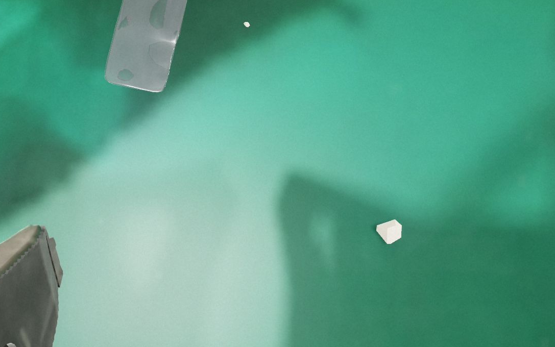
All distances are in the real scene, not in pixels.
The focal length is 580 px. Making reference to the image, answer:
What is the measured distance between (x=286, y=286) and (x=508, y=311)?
6.7 cm

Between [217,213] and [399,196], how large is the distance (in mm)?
58

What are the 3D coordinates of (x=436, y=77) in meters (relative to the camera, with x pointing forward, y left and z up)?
(0.181, -0.050, 0.030)

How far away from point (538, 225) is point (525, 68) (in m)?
0.048

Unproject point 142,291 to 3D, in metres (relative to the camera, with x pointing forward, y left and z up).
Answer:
(0.189, 0.044, -0.038)

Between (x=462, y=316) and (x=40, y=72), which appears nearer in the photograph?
(x=462, y=316)

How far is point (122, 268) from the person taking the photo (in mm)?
191

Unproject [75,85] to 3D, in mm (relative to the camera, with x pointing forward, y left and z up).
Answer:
(196, 69, 30)

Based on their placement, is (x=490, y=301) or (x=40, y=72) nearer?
(x=490, y=301)

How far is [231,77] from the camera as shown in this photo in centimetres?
19.0

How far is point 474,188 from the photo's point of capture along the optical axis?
17.8 cm

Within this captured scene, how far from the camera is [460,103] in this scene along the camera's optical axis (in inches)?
7.09

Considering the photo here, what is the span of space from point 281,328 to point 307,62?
0.085 metres

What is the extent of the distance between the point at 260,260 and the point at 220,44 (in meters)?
0.071

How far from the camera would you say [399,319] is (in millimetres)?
179

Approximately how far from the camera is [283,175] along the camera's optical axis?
18.6cm

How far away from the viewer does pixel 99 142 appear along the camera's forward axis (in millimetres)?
194

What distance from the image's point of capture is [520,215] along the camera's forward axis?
17.6 cm

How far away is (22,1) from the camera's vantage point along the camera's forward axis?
0.200m

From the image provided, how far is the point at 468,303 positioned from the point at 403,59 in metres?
0.077

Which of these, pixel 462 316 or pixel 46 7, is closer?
pixel 462 316
